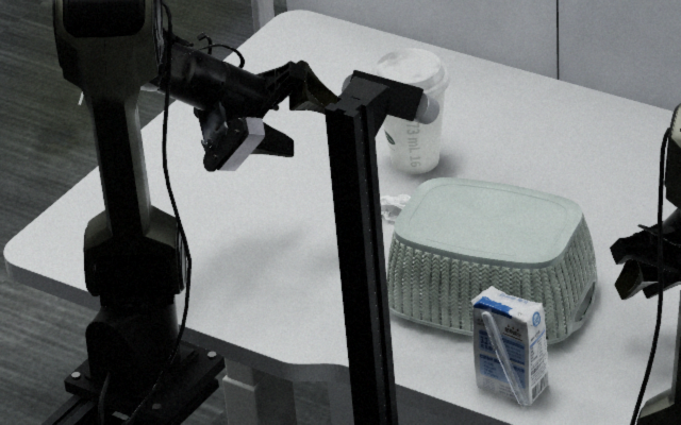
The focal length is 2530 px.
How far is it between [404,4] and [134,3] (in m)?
0.824

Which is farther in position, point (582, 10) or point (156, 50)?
point (582, 10)

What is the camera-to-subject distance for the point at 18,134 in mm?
4387

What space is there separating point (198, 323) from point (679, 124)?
72.0 cm

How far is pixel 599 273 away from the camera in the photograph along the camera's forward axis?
271.8cm

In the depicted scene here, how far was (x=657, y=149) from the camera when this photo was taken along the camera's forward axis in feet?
9.514

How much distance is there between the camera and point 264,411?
10.355ft

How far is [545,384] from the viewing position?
2564 millimetres

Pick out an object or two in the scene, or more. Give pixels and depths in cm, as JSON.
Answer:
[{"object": "green basket", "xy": [509, 240], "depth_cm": 260.3}]

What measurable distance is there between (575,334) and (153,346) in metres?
0.443

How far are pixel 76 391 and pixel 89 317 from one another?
1.373 metres

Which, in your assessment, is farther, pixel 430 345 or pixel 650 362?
pixel 430 345

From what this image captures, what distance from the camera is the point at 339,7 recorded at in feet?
10.423

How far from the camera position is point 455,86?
119.63 inches

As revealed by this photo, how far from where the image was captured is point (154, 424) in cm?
253.5

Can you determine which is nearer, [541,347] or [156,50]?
[156,50]

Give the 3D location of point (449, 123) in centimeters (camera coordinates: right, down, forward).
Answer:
(12.8, -10.4, 297.5)

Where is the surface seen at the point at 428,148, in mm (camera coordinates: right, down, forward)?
(100, -73, 2874)
